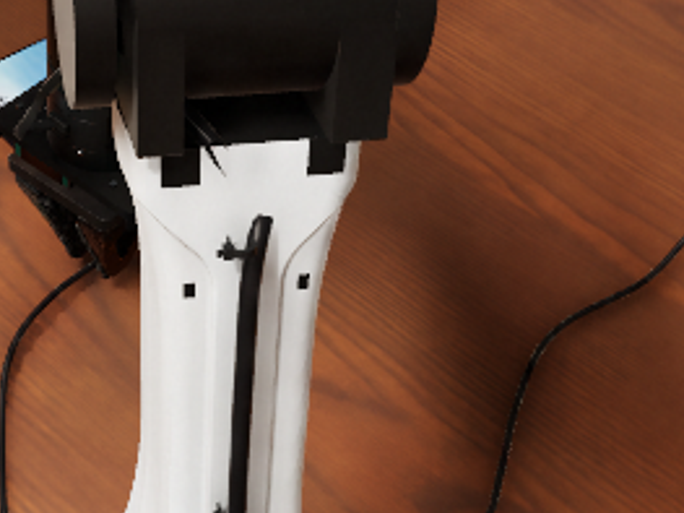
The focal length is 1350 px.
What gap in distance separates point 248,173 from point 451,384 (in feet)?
1.397

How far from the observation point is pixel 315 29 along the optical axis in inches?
13.08

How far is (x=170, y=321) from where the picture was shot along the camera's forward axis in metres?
0.378

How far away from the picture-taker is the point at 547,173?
882 millimetres

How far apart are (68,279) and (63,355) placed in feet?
0.150

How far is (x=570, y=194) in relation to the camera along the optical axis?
2.865 ft

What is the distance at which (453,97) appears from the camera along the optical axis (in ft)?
3.007

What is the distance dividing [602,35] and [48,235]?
1.424 feet

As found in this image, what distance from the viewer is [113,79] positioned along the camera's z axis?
32.6 cm

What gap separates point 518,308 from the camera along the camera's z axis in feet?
2.639

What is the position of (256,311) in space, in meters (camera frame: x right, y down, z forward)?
(-0.024, 0.015, 0.369)

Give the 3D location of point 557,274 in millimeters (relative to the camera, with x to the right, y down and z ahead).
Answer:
(128, 11, 827)

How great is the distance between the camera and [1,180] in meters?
0.805

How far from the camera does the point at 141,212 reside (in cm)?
36.0

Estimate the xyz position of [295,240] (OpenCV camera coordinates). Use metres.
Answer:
(-0.013, -0.004, 0.370)

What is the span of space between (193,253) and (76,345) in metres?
0.390

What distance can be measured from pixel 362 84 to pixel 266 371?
0.094 metres
